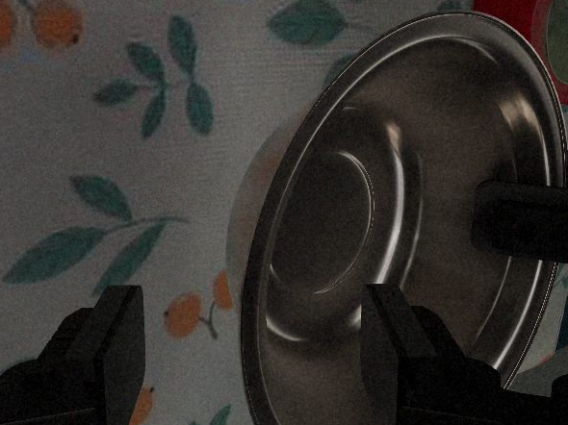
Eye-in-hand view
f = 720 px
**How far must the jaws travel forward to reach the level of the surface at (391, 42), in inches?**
About 1.0 inches

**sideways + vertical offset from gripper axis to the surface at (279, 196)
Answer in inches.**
Right: 0.2 inches, then up: 1.1 inches

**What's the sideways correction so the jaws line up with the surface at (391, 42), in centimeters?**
Right: 3.1 centimeters

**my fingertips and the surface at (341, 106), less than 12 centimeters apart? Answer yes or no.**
Yes

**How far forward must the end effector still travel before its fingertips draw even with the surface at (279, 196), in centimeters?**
About 0.6 centimeters

